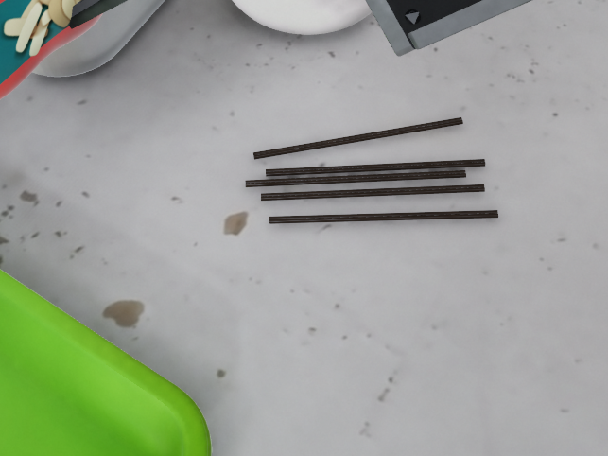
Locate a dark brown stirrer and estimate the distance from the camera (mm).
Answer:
[441, 123], 540 mm

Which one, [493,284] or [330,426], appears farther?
[493,284]

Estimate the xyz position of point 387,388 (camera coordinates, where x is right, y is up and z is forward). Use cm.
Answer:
(3.9, -7.6, 45.1)

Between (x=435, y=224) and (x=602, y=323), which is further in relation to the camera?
(x=435, y=224)

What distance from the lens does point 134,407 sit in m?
0.414

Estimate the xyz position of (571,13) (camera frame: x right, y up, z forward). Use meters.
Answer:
(0.166, 0.134, 0.592)

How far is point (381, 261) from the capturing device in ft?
1.613

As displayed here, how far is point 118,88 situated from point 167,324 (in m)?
0.170

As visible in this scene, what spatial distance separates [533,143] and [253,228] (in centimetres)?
16.6

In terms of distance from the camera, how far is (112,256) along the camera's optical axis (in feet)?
1.629

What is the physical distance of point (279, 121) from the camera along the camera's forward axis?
0.548 m

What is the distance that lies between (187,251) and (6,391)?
118mm

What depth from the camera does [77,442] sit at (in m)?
0.433

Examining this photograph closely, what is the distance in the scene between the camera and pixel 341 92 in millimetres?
560

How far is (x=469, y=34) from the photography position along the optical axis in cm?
58.4

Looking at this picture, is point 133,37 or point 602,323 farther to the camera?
point 133,37

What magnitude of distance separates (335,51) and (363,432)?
248 millimetres

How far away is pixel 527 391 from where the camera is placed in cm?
45.0
